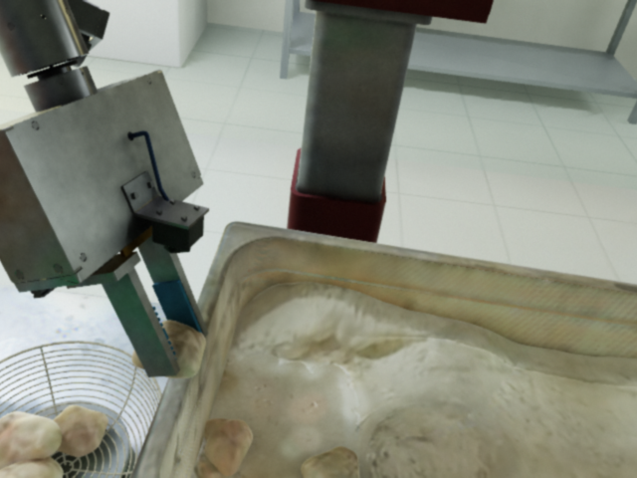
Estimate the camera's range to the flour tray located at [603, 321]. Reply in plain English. Its depth is about 601 mm.
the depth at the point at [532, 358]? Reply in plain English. About 622 mm.
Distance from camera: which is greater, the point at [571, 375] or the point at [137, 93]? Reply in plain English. the point at [571, 375]
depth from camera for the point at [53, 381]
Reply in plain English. Estimated at 590 mm.
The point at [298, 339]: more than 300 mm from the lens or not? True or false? true
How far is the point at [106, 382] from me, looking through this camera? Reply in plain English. Roughly 596 mm.
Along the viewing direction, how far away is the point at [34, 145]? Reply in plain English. 285 mm from the camera.
